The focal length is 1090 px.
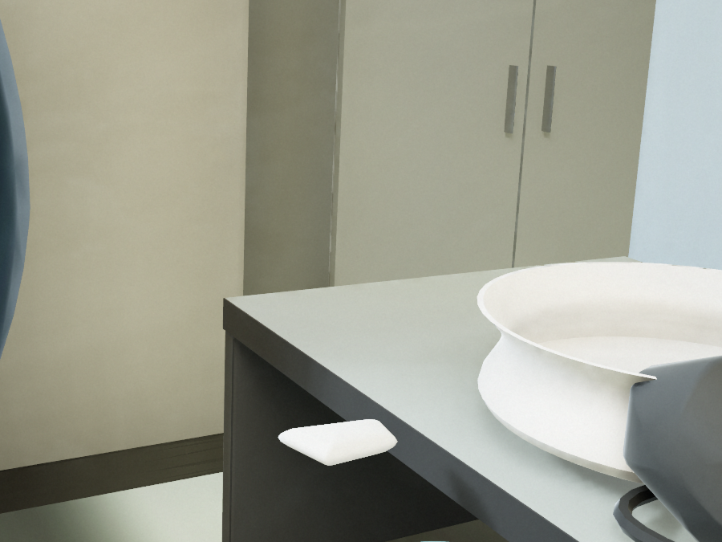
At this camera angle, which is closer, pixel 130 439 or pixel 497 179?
pixel 497 179

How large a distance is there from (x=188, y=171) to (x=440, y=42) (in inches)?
26.51

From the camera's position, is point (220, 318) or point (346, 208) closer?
point (346, 208)

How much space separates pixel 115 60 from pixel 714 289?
1.920 m

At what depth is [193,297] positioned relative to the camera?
256.5cm

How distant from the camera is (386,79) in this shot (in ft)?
6.987

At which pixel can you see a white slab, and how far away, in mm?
[331,445], 483 mm

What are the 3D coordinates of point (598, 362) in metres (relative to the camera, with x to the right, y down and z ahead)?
(0.138, 0.053, 0.631)

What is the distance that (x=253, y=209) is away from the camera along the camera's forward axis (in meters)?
2.503

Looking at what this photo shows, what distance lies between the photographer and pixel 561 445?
48.0 centimetres

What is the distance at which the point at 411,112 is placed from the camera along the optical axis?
217.7 centimetres

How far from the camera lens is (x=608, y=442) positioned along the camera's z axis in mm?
468

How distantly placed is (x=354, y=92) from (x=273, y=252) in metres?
0.480

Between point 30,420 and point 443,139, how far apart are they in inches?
43.82

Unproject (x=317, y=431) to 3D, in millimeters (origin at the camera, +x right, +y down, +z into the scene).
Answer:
(-20, 73, 494)

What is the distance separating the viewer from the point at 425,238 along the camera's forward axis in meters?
2.268

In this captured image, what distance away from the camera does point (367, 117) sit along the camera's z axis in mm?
2129

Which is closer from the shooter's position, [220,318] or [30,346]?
[30,346]
